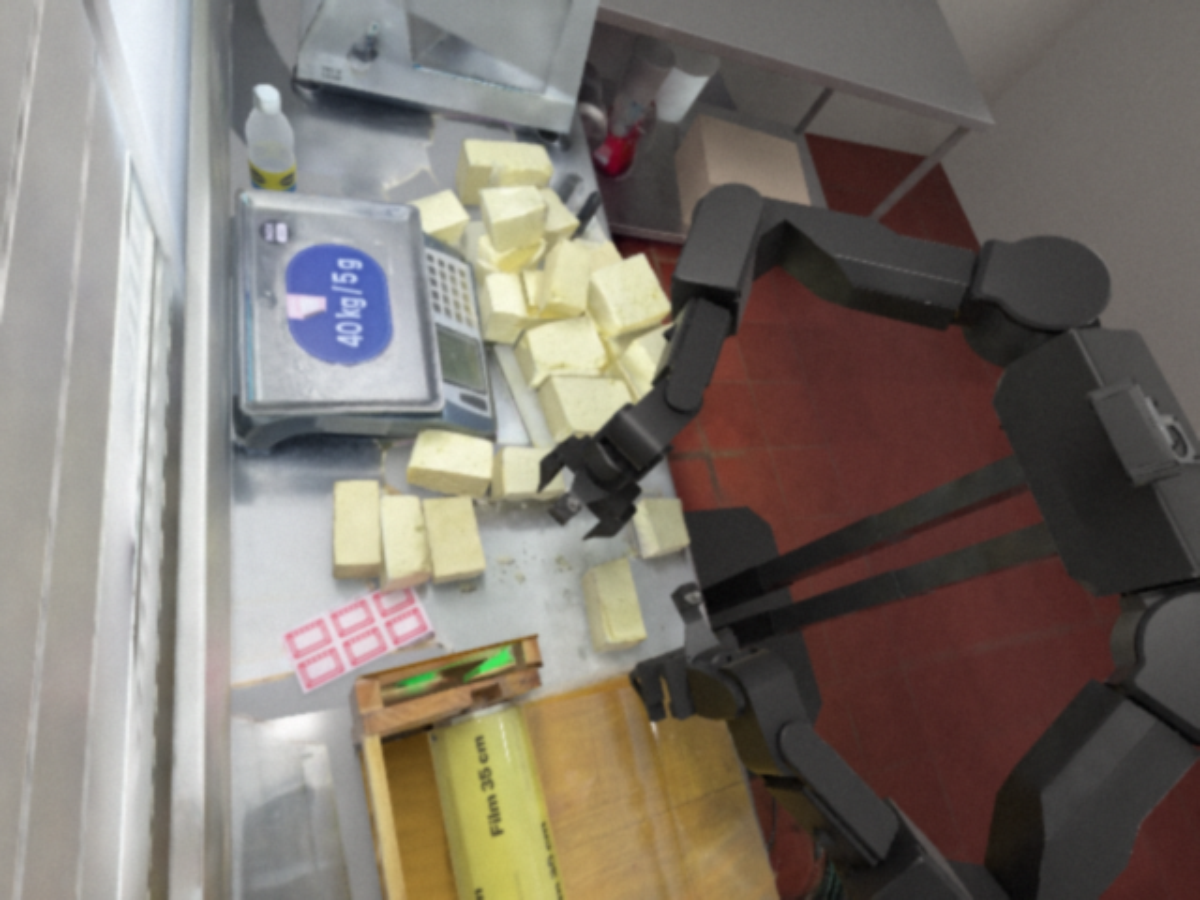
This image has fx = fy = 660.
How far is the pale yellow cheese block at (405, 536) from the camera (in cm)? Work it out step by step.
True size: about 12.2 cm
Edge pixels: (405, 495), (405, 588)
Apparent size = 588 - 495 = 93 px
Distance = focal length * true size / apparent size = 660 * 12.2 / 93 = 86.6 cm
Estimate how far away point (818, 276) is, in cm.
84.7
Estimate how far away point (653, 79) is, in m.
2.050
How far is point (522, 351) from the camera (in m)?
1.055
